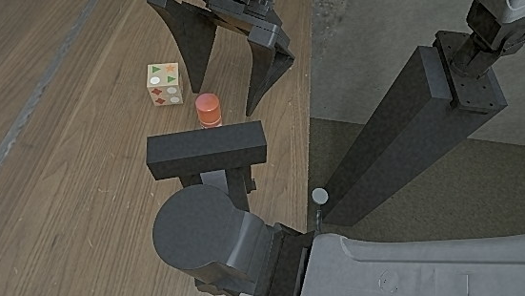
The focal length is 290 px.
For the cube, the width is six centimetres.
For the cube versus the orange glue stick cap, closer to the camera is the orange glue stick cap.
